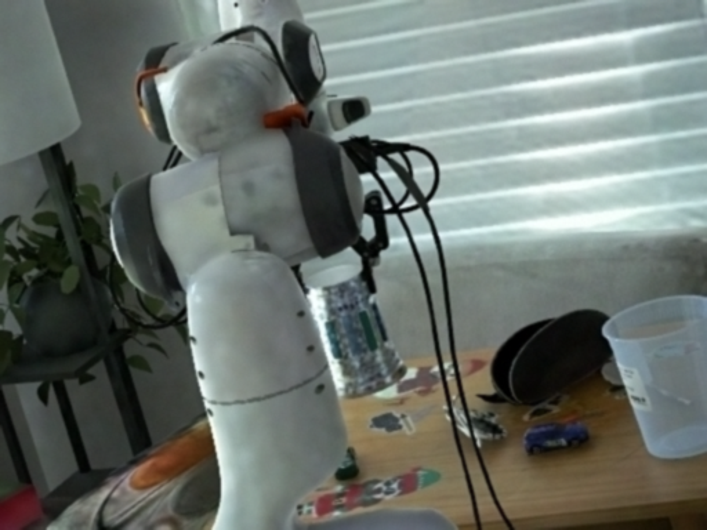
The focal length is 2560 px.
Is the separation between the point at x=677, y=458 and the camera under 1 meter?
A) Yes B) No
B
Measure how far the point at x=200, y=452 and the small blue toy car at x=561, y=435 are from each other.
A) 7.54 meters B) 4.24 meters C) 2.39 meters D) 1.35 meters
D
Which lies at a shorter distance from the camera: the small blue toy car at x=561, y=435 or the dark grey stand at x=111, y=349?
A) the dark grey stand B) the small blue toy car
B
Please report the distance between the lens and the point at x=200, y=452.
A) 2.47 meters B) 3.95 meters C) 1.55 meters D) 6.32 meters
B
